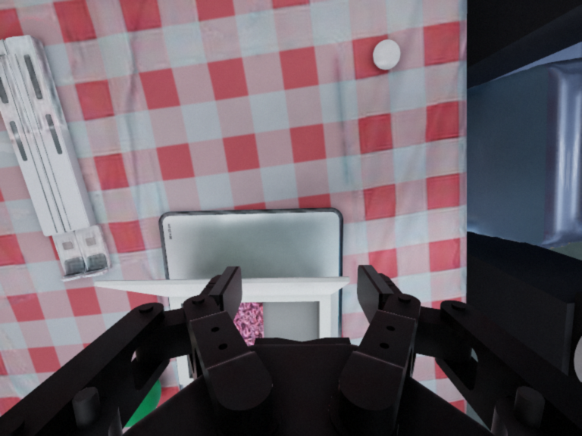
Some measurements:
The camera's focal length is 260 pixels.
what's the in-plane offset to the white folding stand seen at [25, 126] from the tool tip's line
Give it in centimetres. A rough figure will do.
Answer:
That's 31 cm left and 11 cm up.
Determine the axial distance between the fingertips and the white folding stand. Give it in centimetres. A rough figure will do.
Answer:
It's 17 cm.
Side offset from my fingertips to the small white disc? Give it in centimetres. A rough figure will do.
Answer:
10 cm right to line up with the small white disc.
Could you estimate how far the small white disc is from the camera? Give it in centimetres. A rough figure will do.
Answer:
Around 28 cm.
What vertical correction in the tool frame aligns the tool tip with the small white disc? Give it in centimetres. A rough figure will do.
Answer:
It's 19 cm up.
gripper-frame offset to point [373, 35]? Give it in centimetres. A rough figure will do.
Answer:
Shift 8 cm right, 21 cm up and 18 cm forward.
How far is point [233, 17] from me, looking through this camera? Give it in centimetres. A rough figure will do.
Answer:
Somewhere near 29 cm.
